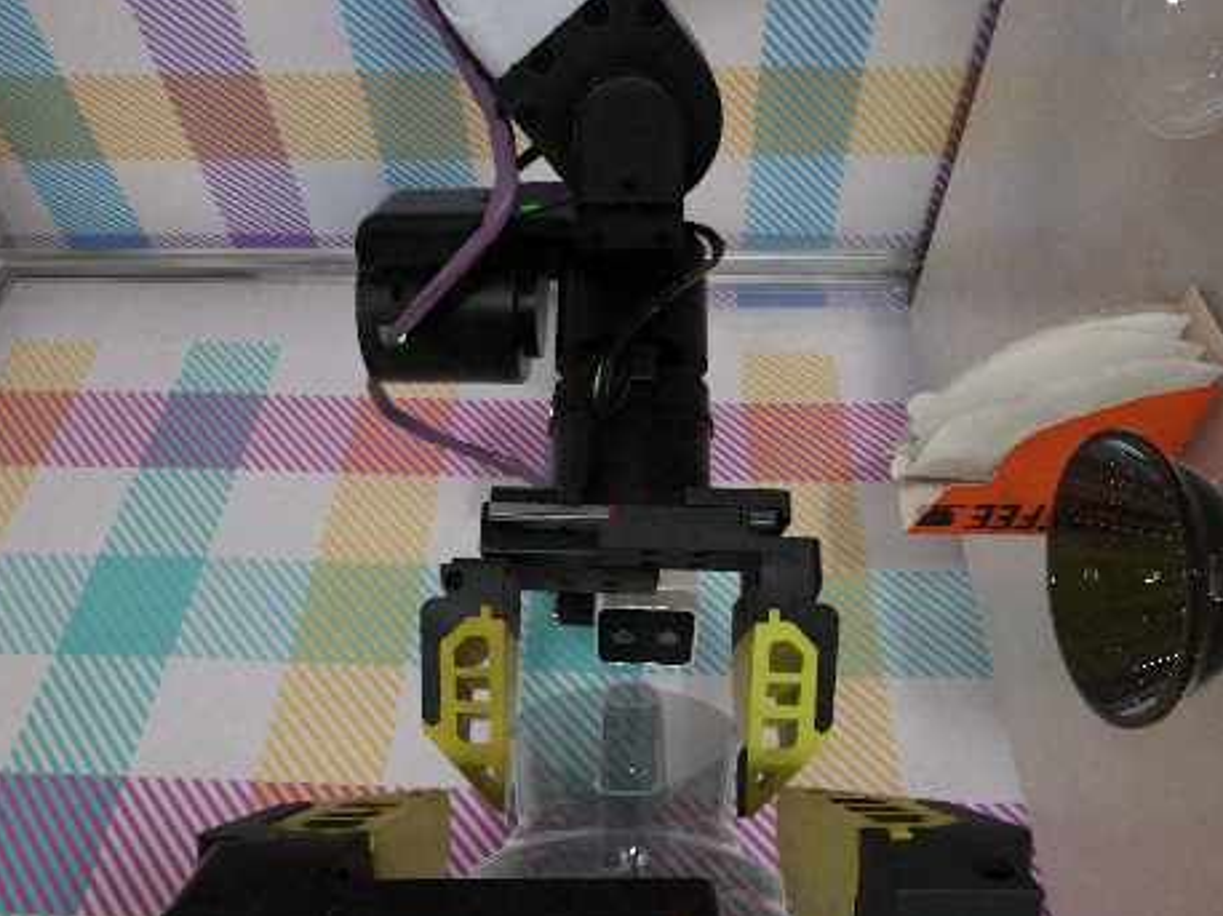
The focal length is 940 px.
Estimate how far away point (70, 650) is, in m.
0.699
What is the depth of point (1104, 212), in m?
0.517
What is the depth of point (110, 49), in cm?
80.1
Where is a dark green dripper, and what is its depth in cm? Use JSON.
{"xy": [1173, 567], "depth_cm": 36.5}
